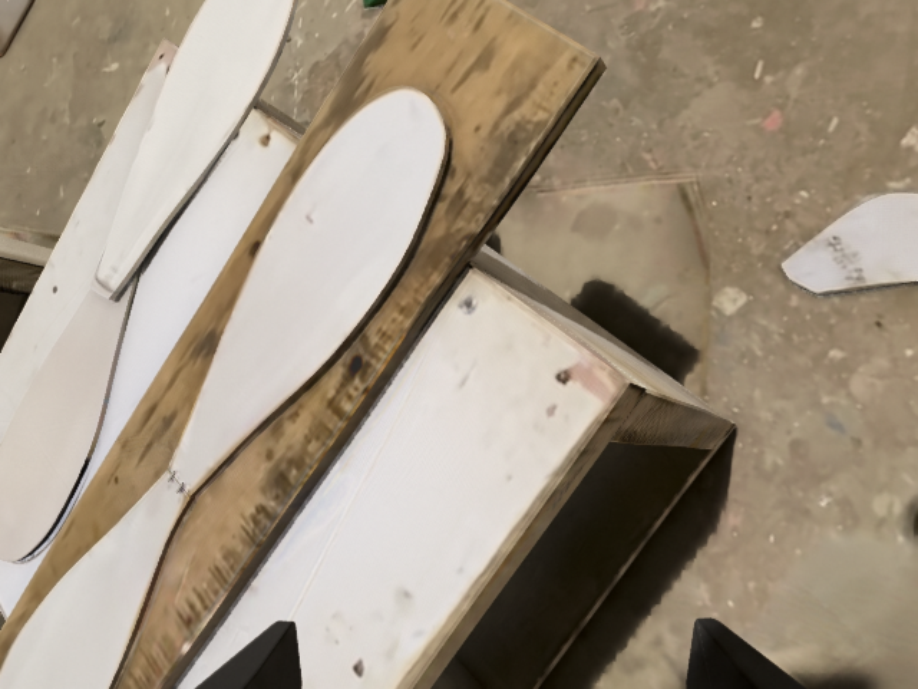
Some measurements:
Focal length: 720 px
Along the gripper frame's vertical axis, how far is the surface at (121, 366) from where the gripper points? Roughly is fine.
Move 6 centimetres down.
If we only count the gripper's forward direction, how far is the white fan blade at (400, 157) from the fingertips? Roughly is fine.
The white fan blade at (400, 157): 20 centimetres.
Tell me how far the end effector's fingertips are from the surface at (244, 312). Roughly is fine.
It's 24 centimetres.
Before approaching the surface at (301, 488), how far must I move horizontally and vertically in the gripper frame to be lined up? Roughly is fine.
You'd move 8 centimetres left and 8 centimetres down.
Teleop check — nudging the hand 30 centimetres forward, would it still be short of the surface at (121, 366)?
No
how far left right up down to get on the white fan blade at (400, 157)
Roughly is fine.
Jog 3 centimetres left and 5 centimetres up.
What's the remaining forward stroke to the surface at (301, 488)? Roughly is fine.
That'd be 17 centimetres.
